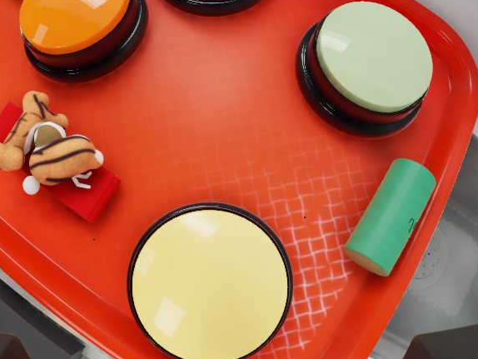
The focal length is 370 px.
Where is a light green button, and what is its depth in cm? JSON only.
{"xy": [367, 49], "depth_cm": 18.2}
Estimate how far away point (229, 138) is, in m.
0.210
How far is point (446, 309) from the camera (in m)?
0.277
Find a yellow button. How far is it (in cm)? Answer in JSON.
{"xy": [192, 312], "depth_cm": 15.3}
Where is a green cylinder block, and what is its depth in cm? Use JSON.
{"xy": [386, 236], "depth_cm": 17.4}
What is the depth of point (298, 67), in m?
0.208
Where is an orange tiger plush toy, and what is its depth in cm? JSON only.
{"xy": [35, 126], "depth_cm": 18.0}
